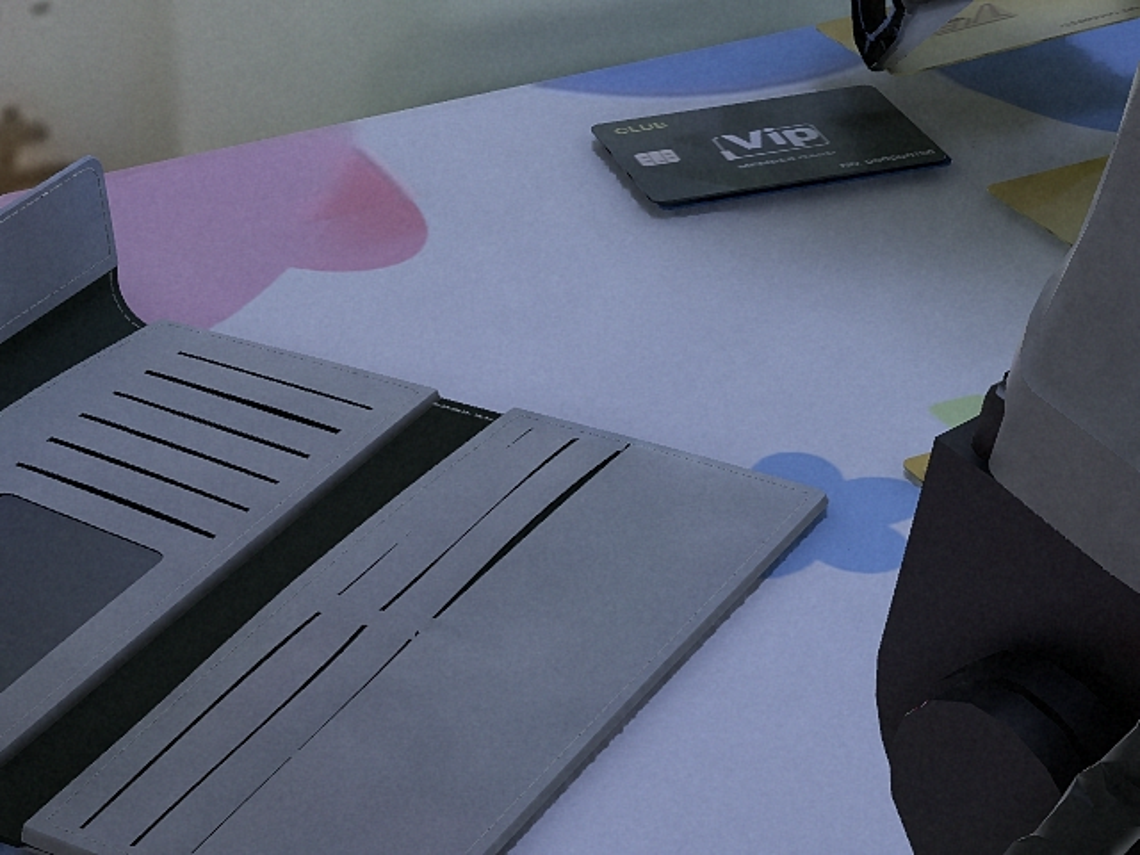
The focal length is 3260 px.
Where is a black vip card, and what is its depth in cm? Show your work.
Position in the image: (861, 139)
Endpoints: (620, 165), (911, 122)
Apparent span = √((911 − 620)² + (165 − 122)²) = 294 px
Actual span ≈ 8.6 cm
Depth = focal length × actual span ÷ apparent span = 3260 × 8.6 ÷ 294 = 95.4 cm
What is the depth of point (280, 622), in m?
0.682
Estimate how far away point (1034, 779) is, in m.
0.414
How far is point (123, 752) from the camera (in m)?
0.642
